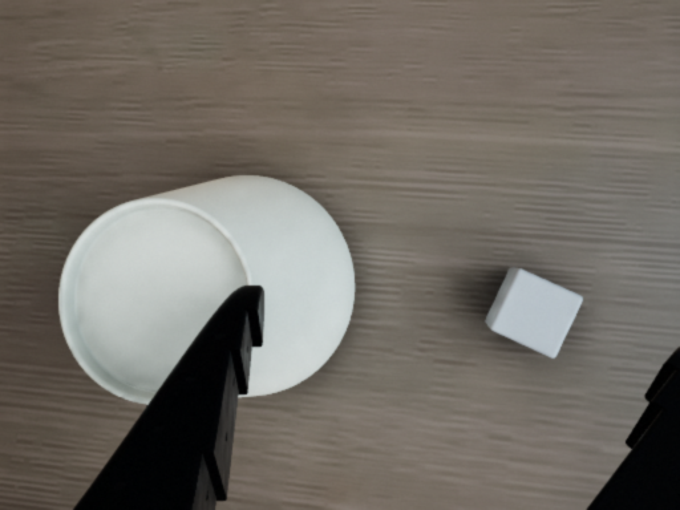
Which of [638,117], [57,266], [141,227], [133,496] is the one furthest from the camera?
[57,266]

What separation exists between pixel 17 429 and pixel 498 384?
16.5 cm

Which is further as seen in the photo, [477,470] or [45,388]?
[45,388]

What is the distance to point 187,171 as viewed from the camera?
0.218m

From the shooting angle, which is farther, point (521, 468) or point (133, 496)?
point (521, 468)

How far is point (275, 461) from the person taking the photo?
0.703 ft

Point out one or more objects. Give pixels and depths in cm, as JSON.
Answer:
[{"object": "white block", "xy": [518, 304], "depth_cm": 18.2}]

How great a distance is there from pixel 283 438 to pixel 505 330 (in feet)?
0.269

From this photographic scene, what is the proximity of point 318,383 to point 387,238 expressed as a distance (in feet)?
0.171

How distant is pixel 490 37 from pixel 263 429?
0.476 feet

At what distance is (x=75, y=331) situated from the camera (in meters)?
0.149

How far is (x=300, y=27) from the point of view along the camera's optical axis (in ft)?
0.697

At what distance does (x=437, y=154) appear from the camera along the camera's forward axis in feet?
0.676

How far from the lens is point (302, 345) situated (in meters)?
0.176

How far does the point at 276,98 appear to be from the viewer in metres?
0.214

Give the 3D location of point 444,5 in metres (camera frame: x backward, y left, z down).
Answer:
(-0.206, -0.033, -0.079)

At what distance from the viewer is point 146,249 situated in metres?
0.149

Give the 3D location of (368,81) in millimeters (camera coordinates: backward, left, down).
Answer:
(-209, -9, -56)
